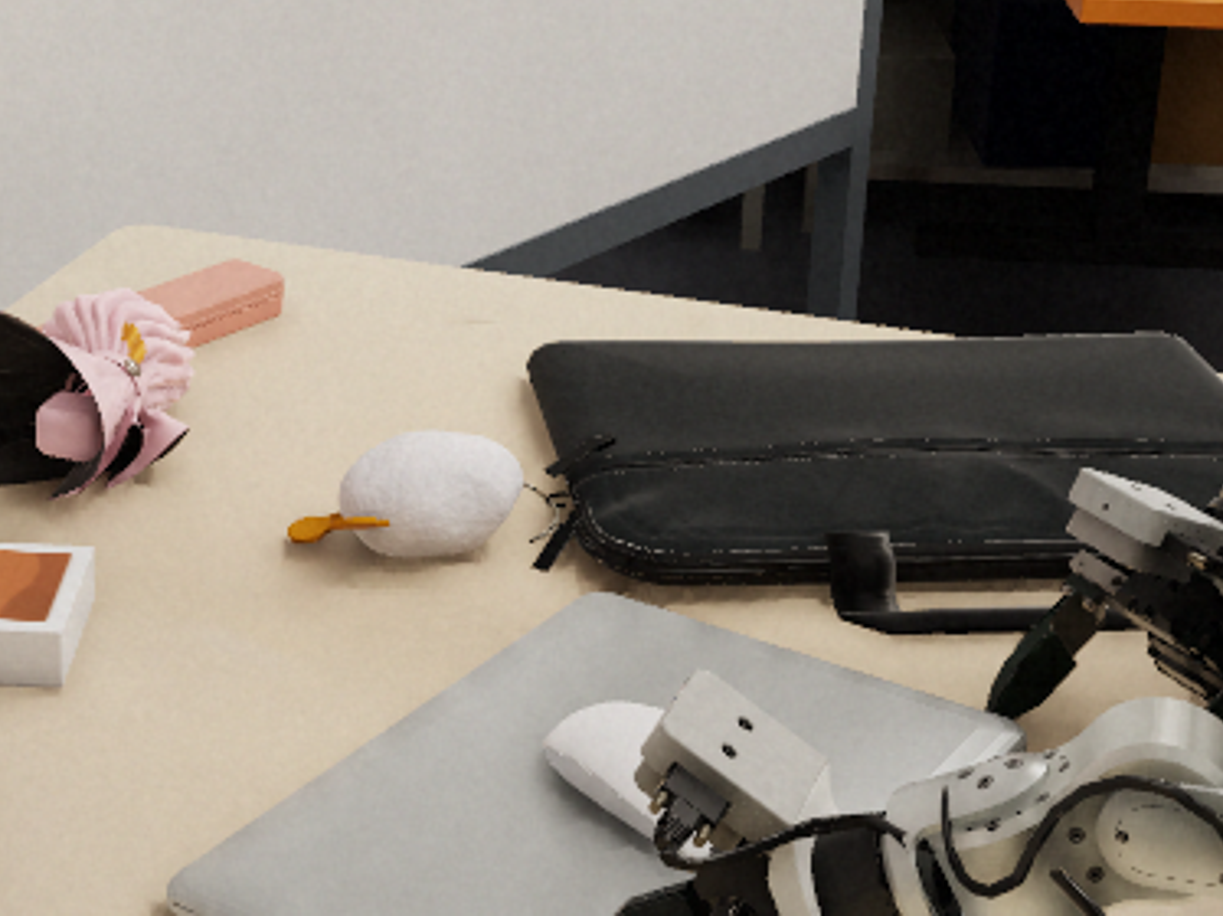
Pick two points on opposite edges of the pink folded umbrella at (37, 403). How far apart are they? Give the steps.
Actual span ≈ 9.5 cm
Edge pixels: (22, 321), (56, 497)
Span in pixels = sqrt((56 - 22)^2 + (497 - 321)^2) = 179 px
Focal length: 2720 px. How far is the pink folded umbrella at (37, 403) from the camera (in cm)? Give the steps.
Depth = focal length * actual span / span in pixels = 2720 * 9.5 / 179 = 144.4 cm
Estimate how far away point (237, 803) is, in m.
1.133
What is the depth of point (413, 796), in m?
1.104
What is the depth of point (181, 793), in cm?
113.9
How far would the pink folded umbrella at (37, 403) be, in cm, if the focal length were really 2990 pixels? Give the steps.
Depth = focal length * actual span / span in pixels = 2990 * 9.5 / 179 = 158.7 cm
